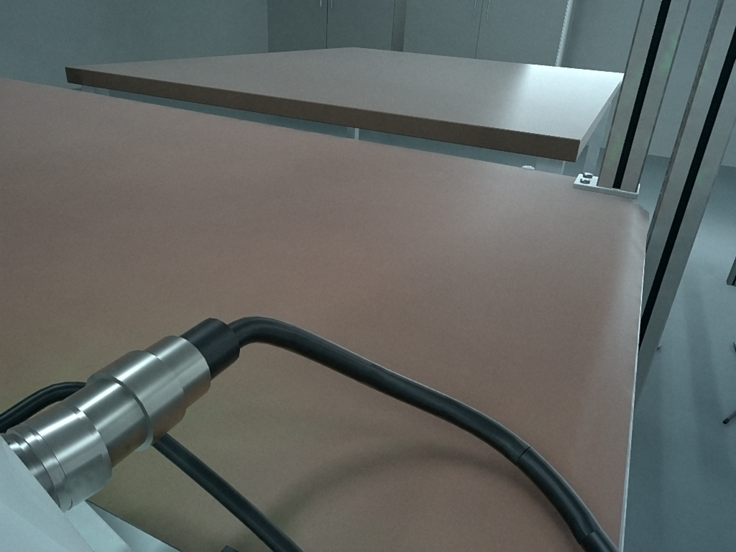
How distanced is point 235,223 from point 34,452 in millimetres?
333

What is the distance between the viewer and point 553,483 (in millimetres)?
196

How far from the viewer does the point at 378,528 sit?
0.190 metres

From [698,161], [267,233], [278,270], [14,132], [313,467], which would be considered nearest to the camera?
[313,467]

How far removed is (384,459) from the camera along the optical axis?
21.9 centimetres

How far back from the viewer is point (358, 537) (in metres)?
0.186

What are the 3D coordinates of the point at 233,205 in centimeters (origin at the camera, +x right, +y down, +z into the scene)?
(-11.7, -6.2, 47.7)

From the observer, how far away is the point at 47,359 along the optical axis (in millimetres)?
264

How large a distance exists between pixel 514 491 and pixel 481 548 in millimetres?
30

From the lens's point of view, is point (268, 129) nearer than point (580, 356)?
No

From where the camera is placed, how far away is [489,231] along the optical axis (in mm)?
458

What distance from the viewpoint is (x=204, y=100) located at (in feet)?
3.635

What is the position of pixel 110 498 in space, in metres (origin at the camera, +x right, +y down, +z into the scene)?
(-0.091, 0.079, 0.194)

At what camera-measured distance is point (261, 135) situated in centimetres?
73.0

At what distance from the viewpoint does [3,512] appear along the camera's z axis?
3.41 inches

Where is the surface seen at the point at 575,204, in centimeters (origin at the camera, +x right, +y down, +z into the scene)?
(20.4, -7.0, 53.9)

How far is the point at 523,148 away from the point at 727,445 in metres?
1.019

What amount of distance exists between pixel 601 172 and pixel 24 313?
1.729 feet

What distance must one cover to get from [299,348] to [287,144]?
53.4 cm

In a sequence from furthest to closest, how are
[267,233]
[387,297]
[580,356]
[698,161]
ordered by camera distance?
[698,161]
[267,233]
[387,297]
[580,356]

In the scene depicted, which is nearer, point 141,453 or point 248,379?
point 141,453

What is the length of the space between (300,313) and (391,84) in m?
1.103

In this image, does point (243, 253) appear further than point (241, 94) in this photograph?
No
